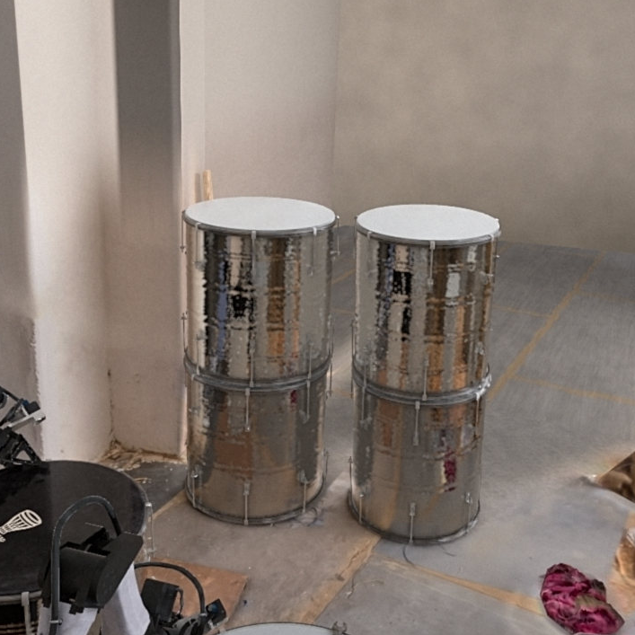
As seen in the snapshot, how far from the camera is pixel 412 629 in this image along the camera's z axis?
6.290 feet

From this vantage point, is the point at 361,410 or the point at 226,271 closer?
the point at 226,271

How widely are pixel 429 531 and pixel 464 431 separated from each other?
320 millimetres

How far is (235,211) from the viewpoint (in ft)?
7.10

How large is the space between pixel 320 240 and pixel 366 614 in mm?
974

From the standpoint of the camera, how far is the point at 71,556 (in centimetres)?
107.2

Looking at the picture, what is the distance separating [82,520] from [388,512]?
0.98m

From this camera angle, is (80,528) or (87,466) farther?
(87,466)

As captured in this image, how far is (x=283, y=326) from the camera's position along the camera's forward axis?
6.846 ft

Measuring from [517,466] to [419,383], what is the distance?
0.80 metres

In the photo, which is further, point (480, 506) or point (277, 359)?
point (480, 506)

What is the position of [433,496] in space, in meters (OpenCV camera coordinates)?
(0.329, 0.504, 2.175)

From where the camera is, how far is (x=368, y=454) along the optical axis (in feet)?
7.26

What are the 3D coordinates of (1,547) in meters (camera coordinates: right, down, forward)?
(-0.582, 0.422, 1.442)

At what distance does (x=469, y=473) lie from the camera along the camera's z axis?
220.7cm

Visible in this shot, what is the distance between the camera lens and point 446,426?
2097mm

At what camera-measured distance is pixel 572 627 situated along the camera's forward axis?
190.1 centimetres
